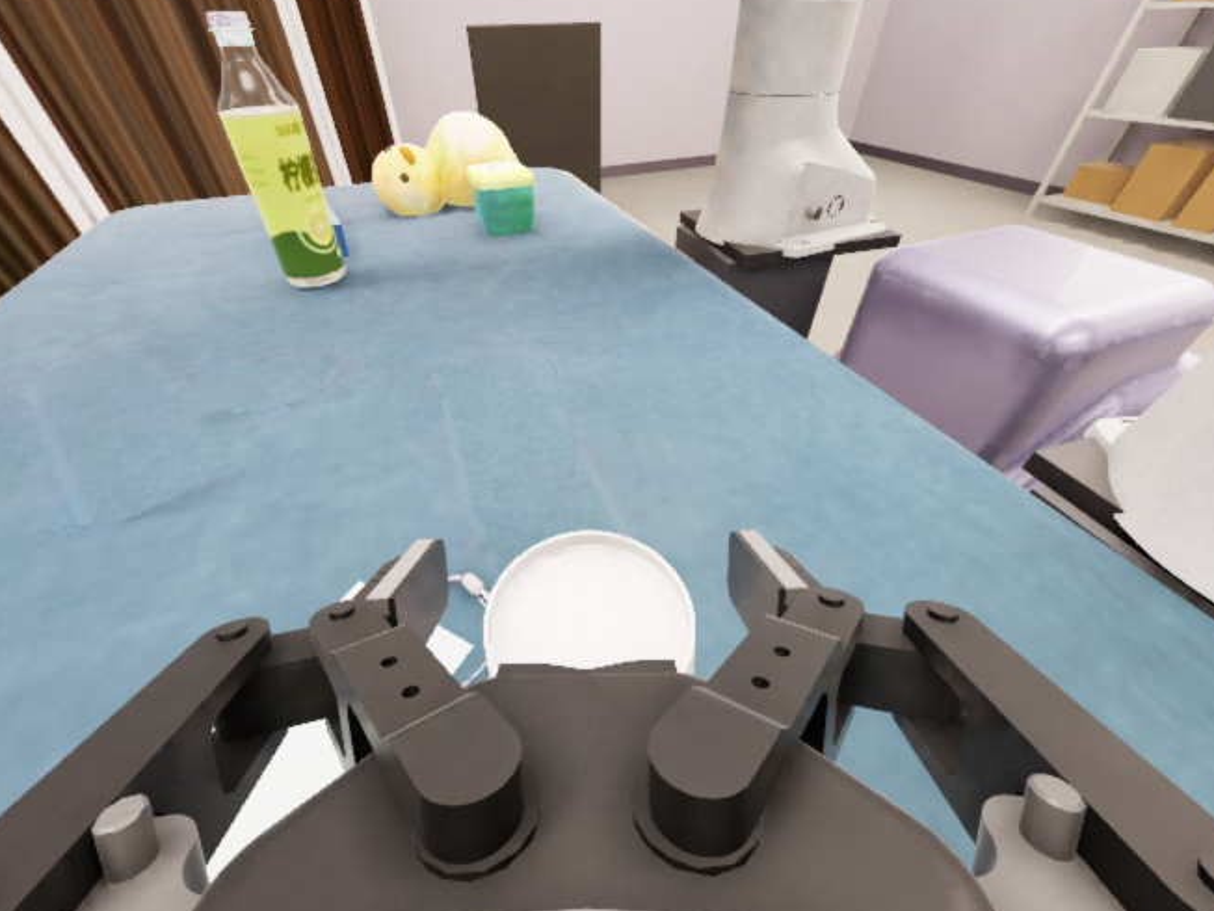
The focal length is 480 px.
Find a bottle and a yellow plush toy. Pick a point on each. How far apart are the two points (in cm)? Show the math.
Bottle: at (313, 253), depth ≈ 47.5 cm
Yellow plush toy: at (473, 142), depth ≈ 64.8 cm
Offset in the image plane ≈ 25.0 cm
Depth offset = 64.8 − 47.5 = 17.3 cm
Straight-line distance = √(offset in the image plane² + depth offset²) = √(25.0² + 17.3²) = 30.4 cm
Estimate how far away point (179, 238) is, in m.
0.628
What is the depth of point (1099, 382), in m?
0.402
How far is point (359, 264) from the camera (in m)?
0.548
